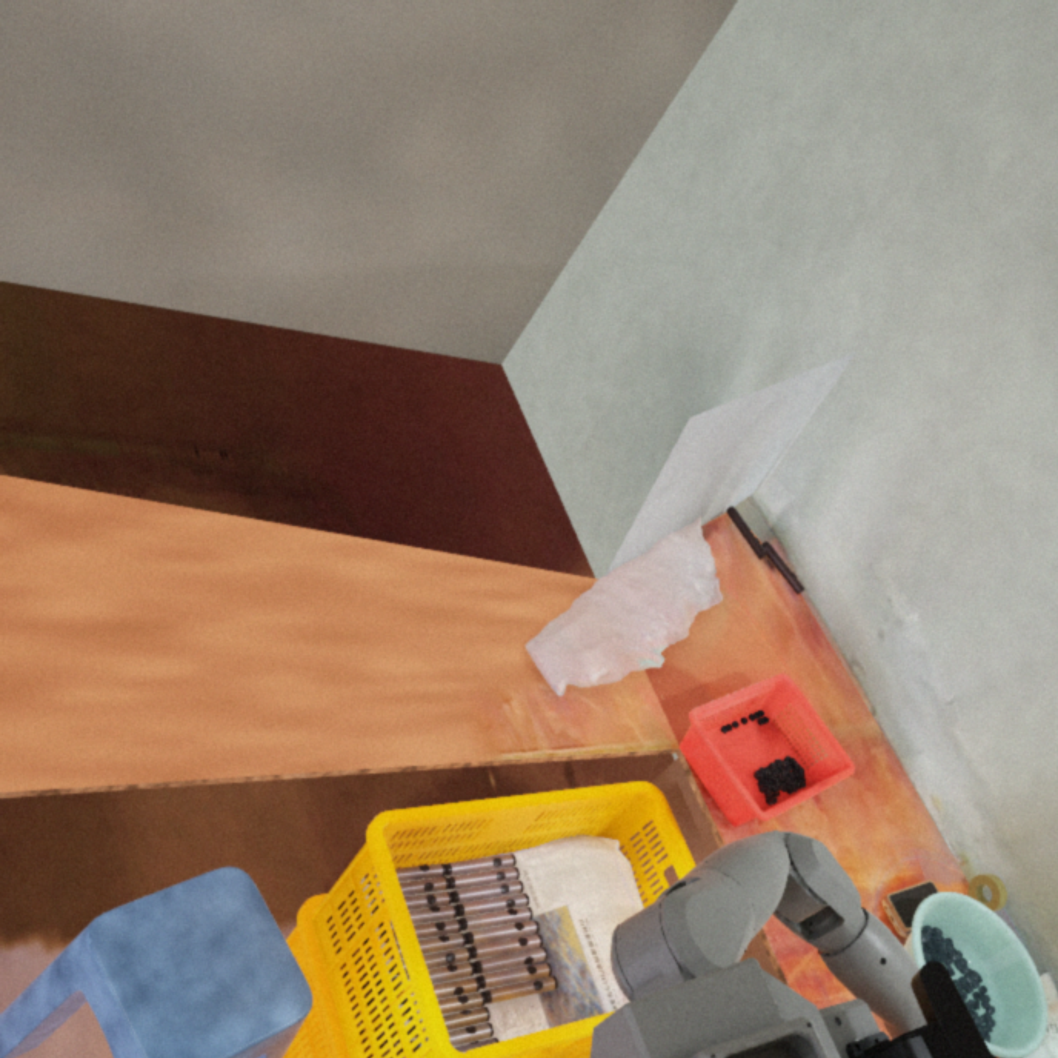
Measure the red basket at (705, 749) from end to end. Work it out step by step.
Actual span ≈ 23.9 cm
Edges: (731, 693), (793, 805)
Span in the image = √((793 - 731)² + (805 - 693)²) = 128 px
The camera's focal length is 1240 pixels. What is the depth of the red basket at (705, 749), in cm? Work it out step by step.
Distance from the camera = focal length · actual span / span in the image = 1240 · 23.9 / 128 = 231.5 cm
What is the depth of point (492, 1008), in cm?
203.1
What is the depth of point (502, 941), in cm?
209.2
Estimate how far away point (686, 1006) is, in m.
1.144
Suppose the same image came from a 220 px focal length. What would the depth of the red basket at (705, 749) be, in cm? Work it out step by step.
Distance from the camera = focal length · actual span / span in the image = 220 · 23.9 / 128 = 41.1 cm
